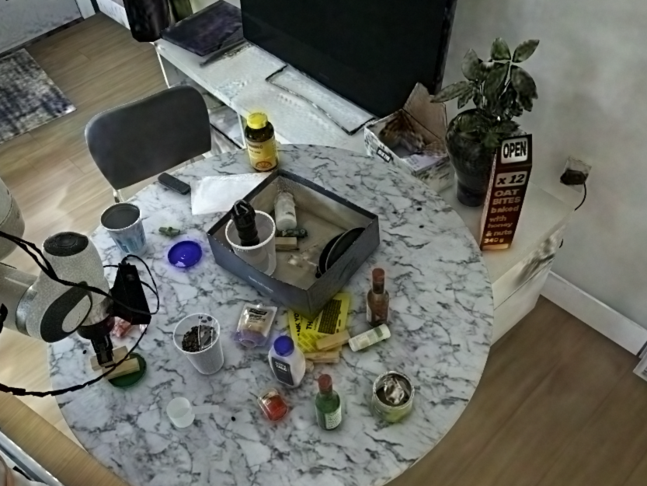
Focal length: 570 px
From the camera's point of view, is the potted plant at (471, 144) or the green lid at (128, 379) farther away?
potted plant
Depth difference? the chair at (145, 127) vs. the open can at (397, 384). Measure in meters. Number only.
0.76
Tell me how far into the scene the cup at (213, 361) sits, measured from the camera. Measure in meters. Number only.
1.19
Ranking the spot at (373, 421) and the spot at (466, 134) by distance from the camera, which comes out farther?
spot at (466, 134)
Is the camera more than 3 m away from the spot at (400, 343)? (yes/no)
No
hey which is further back, the spot at (213, 184) or the spot at (569, 340)
spot at (569, 340)
